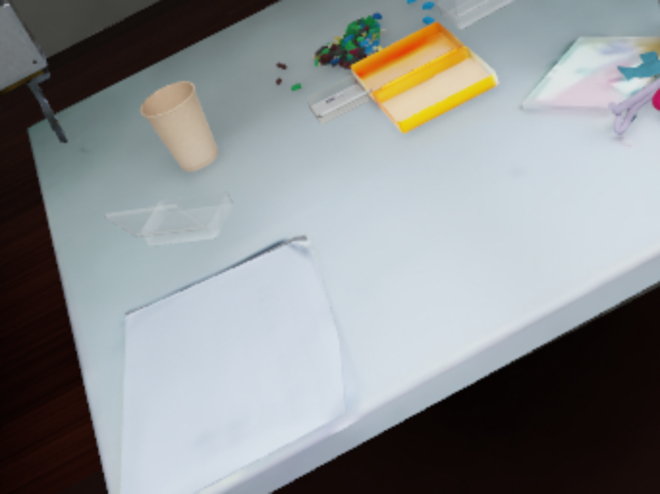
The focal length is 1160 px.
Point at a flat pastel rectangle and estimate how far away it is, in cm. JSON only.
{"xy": [599, 56], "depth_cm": 128.9}
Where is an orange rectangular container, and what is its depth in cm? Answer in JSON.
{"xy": [408, 72], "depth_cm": 143.5}
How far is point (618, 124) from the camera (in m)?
1.158
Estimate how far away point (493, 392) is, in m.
2.027
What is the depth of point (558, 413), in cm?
193.2
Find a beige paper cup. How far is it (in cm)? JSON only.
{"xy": [188, 141], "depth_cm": 141.9}
